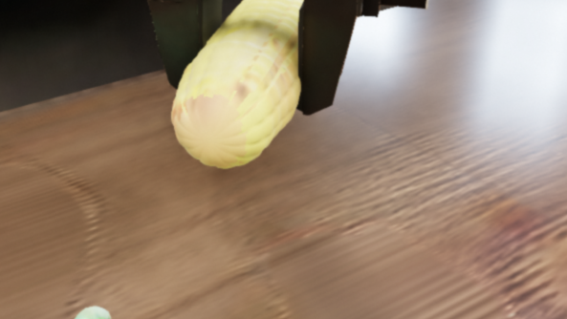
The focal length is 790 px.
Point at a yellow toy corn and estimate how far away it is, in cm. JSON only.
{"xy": [231, 69], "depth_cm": 21.2}
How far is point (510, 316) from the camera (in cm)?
25.4
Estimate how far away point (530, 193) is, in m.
0.314
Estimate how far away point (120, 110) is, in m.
0.373
